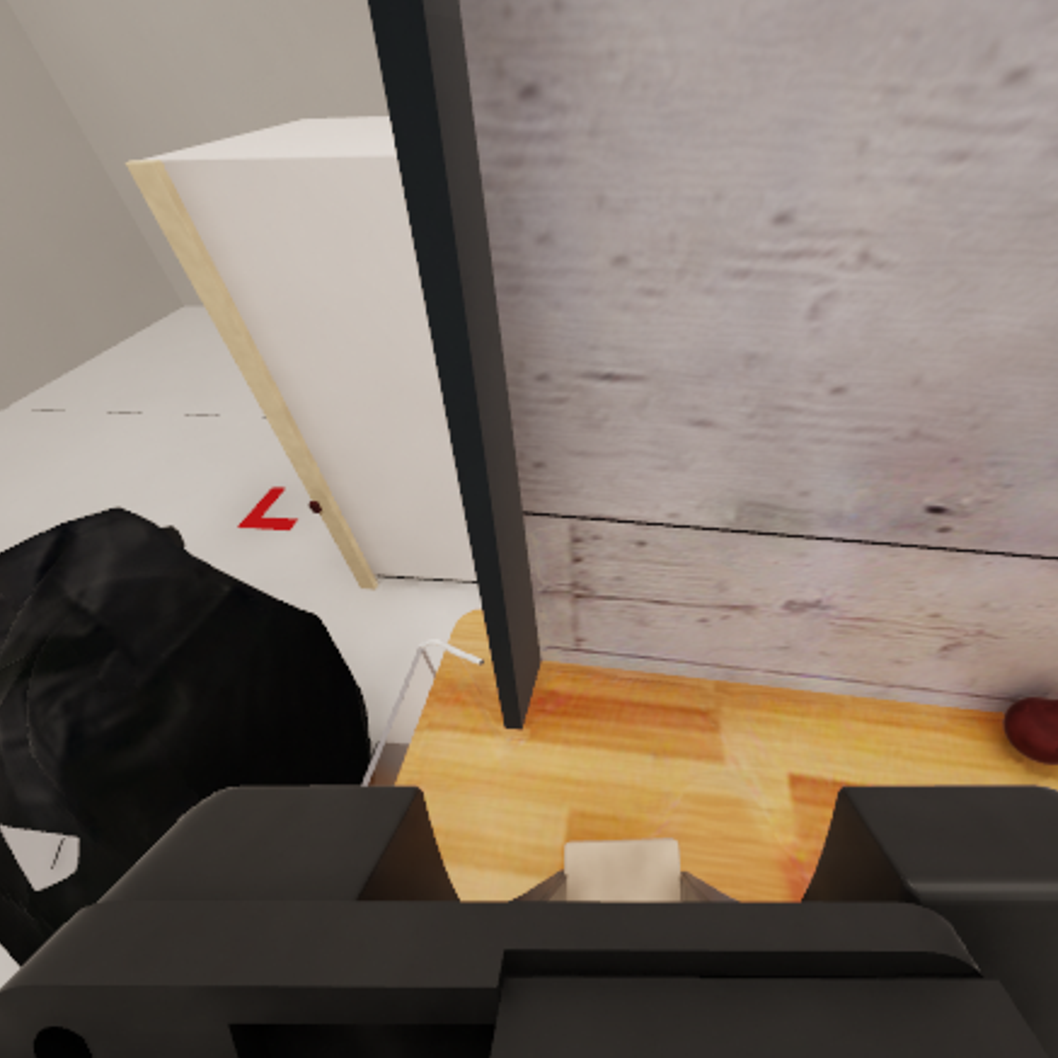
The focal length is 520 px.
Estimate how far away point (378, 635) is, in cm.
124.1
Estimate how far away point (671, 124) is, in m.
0.13
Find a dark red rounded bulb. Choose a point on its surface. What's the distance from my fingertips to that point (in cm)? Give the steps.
Where the fingertips would meet: at (619, 885), depth ≈ 13.5 cm
Dark red rounded bulb: at (1032, 729), depth ≈ 25.3 cm
Forward = object depth − fingertip depth = 25.3 − 13.5 = 11.8 cm
Right of the fingertips ≈ 20.6 cm
Down from the fingertips ≈ 0.5 cm
Straight-line distance = √(forward² + right² + down²) = √(11.8² + 20.6² + 0.5²) = 23.7 cm
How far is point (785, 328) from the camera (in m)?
0.16
